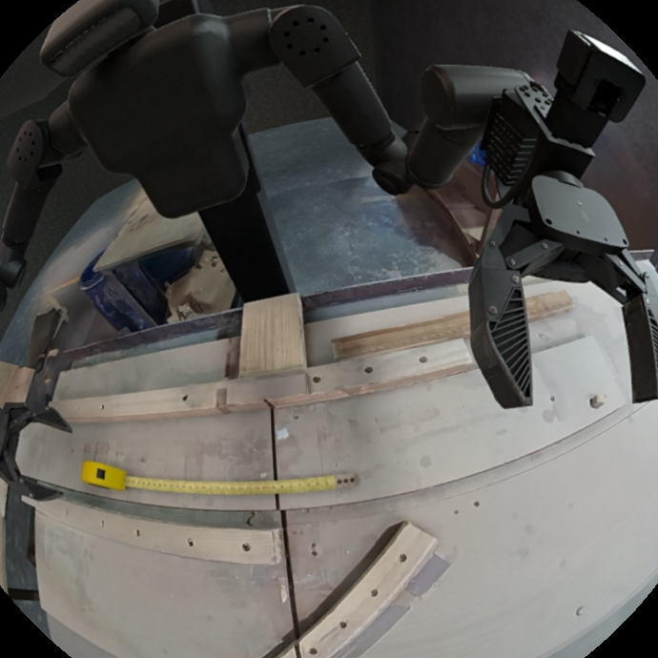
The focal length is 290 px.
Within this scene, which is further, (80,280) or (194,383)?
(80,280)

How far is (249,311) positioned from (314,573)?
371mm

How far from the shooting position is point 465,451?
27.5 centimetres

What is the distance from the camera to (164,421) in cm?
34.6

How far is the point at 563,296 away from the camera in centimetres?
37.1

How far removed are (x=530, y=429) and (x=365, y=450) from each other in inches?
8.09

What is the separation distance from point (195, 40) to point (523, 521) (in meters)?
0.683

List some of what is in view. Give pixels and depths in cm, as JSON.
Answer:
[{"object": "yellow tape measure", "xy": [94, 477], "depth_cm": 24.8}]

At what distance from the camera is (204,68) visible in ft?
0.731

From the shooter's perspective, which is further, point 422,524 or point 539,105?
point 422,524

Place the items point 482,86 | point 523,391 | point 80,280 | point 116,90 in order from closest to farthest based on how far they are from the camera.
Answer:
1. point 523,391
2. point 482,86
3. point 116,90
4. point 80,280

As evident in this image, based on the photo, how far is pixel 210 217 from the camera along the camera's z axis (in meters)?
0.594

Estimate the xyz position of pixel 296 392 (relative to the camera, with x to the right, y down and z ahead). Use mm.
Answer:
(-38, 72, 319)

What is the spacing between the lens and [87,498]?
29.0 cm

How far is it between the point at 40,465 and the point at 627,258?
862 millimetres

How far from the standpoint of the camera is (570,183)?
122mm

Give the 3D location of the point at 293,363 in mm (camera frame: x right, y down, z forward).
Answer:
(-46, 45, 365)

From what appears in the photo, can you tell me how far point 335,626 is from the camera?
18.0cm
